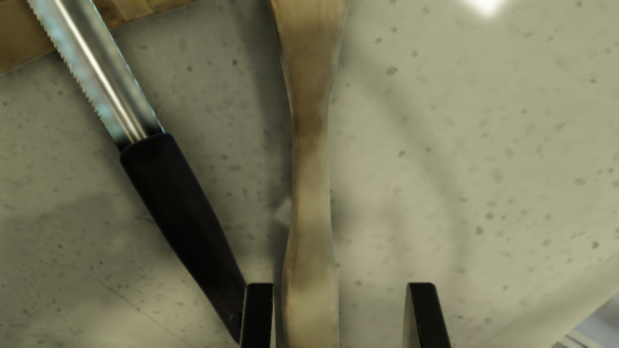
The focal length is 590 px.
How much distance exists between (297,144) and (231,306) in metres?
0.084

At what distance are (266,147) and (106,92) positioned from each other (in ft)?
0.207

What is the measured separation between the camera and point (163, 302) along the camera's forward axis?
27.2cm

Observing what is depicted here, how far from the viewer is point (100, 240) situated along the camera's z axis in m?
0.254

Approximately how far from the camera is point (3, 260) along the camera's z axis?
0.259 meters

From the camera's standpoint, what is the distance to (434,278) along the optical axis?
26.7 centimetres

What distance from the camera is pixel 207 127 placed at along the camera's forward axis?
0.747 ft

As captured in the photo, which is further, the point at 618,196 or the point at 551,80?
the point at 618,196

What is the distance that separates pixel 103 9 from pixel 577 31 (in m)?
0.165

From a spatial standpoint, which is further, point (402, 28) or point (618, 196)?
point (618, 196)

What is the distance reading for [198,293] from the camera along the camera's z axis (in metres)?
0.269

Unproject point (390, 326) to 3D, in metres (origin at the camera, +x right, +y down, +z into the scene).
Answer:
(0.039, 0.073, 0.281)

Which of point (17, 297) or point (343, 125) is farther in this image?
point (17, 297)

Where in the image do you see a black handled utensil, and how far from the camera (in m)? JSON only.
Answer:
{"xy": [117, 101], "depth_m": 0.208}

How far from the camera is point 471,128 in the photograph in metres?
0.229

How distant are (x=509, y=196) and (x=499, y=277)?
4.4 cm

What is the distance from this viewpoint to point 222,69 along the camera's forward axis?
0.709 ft

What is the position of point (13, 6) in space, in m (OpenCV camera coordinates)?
(-0.098, -0.055, 0.193)
